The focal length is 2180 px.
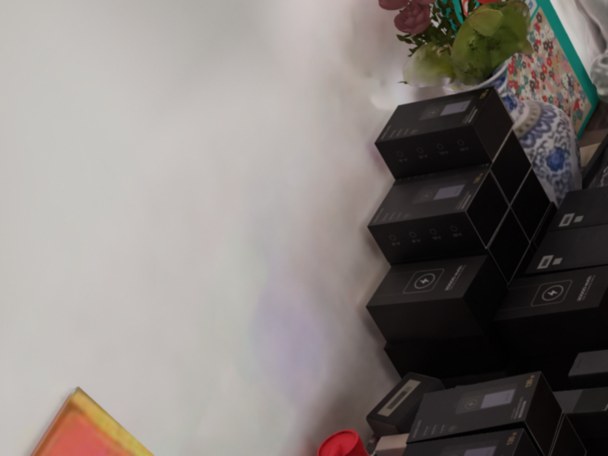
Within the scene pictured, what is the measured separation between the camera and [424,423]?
117.86 inches

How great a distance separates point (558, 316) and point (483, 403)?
0.291 m

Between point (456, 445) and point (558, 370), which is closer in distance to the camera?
point (456, 445)

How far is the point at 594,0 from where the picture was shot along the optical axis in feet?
12.821

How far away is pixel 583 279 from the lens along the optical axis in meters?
3.233

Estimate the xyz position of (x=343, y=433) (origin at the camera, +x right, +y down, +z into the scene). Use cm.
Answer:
(5.8, 30.0, 318.4)

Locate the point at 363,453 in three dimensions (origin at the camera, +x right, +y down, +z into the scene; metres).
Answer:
(0.086, 0.327, 3.154)

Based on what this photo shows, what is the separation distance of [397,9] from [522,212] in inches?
15.00

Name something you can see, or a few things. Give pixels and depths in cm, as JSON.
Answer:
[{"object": "black printed box", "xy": [447, 141], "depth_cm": 334.4}, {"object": "artificial flowers", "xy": [477, 52], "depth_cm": 338.4}]

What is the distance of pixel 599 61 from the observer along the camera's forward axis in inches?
153.83

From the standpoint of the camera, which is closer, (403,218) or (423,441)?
(423,441)

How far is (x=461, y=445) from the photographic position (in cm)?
291.1

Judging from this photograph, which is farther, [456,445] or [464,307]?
[464,307]

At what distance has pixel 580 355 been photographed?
10.392 ft

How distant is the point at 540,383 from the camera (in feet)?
9.677

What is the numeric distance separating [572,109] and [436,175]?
58.6cm

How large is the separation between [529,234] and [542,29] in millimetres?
582

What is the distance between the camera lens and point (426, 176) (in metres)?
3.402
